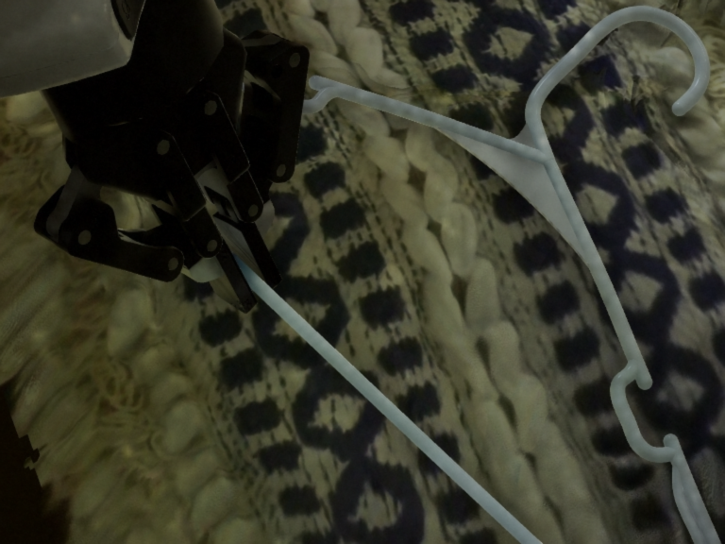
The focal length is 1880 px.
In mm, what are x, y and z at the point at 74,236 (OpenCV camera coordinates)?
(-110, -13, 714)

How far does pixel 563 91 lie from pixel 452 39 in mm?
56

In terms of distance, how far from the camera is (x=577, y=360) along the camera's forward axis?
82.7 cm

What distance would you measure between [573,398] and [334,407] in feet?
0.35

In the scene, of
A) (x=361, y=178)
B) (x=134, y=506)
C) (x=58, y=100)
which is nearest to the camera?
(x=58, y=100)

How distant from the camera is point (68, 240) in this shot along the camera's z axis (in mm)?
715

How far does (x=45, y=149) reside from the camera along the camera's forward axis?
2.765ft

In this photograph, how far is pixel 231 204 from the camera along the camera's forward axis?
0.77 meters

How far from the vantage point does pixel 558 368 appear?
32.50 inches

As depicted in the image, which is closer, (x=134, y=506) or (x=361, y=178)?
(x=134, y=506)

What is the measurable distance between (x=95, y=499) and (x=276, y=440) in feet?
0.26

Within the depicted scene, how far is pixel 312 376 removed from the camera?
2.680 ft

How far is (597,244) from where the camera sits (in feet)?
2.75

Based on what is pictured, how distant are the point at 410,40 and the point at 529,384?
0.17 meters

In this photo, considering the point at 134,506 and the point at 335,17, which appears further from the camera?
the point at 335,17

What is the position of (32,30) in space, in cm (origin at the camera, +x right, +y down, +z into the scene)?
(-10.7, -7.8, 60.9)

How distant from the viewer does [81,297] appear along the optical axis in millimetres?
814
